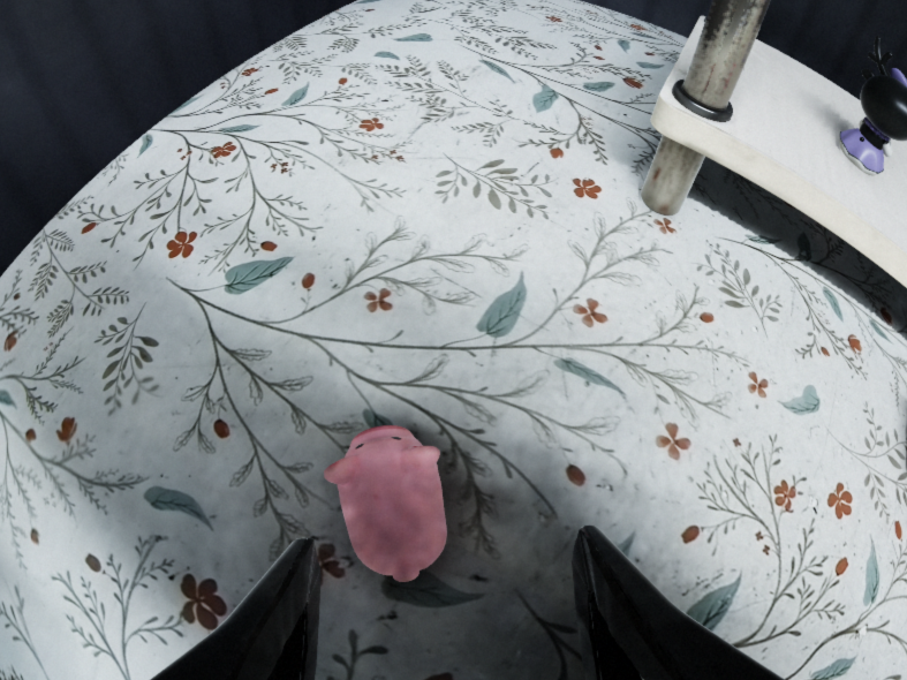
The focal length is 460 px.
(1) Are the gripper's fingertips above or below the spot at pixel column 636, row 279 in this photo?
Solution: below
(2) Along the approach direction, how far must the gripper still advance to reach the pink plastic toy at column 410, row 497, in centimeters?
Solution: 2.6 cm
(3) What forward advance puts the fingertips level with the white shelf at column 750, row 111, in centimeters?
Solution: 13.4 cm
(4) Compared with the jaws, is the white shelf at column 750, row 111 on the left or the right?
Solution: right
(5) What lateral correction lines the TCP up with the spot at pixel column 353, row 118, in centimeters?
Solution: 5.0 cm left
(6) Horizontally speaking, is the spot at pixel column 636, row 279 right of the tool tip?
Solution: yes
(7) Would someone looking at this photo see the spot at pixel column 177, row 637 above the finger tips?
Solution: no
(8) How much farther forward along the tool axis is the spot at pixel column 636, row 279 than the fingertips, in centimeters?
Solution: 12.1 cm
